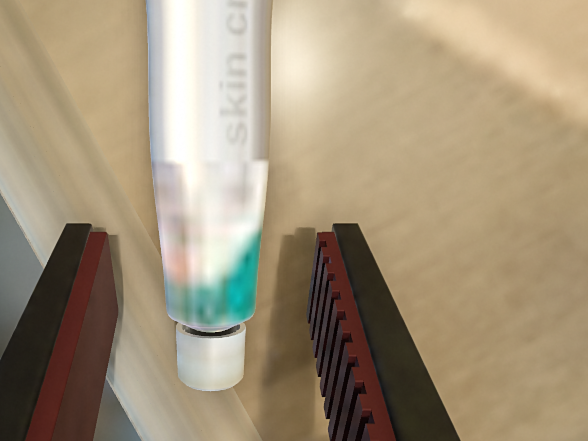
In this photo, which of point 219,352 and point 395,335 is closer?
point 395,335

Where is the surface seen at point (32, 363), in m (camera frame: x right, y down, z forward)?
(-0.035, 0.019, 0.068)

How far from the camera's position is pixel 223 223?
0.350 ft

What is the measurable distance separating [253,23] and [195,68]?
16 mm

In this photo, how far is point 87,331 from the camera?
3.10 inches

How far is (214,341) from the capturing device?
0.357 feet

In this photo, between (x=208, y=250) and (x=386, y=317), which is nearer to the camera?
(x=386, y=317)

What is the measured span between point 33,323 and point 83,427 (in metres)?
0.017

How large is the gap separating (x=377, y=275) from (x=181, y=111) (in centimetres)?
5.0

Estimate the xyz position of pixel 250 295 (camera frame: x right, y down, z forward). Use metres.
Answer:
(-0.009, 0.015, 0.111)

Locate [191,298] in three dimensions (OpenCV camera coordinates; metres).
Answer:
(-0.020, 0.016, 0.106)

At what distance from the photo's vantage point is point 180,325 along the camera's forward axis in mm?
115

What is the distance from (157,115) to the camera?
10.6 centimetres

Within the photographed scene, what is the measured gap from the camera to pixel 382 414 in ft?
0.229

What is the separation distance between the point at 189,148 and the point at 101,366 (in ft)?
0.145

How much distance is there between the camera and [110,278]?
96 millimetres

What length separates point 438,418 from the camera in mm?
69

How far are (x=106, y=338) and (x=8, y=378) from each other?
0.027 meters

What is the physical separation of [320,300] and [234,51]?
5.3 centimetres

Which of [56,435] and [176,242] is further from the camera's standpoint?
[176,242]

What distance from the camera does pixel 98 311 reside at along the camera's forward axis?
0.283 ft
